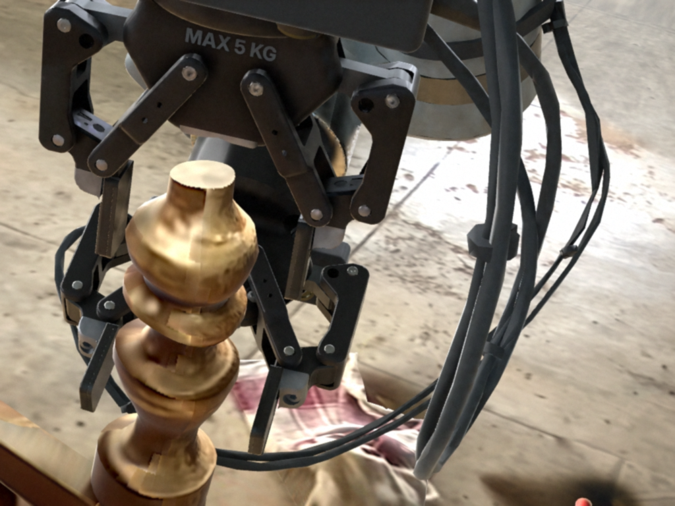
The brown wooden furniture located at x=155, y=456 appears at a camera distance of 52.7 cm.
From the camera, the surface at x=389, y=55 is more distant than the surface at x=49, y=55 by 20.5 cm.
From the lens, the surface at x=174, y=169 is about 48.6 cm away.
Along the camera's viewing axis, the surface at x=130, y=137 is 45.8 cm out.
The surface at x=205, y=370 is at a depth of 51.1 cm.
The estimated depth of the surface at x=115, y=300 from the camera is 55.7 cm.
From the lens, the surface at x=368, y=406 is about 112.8 cm away.
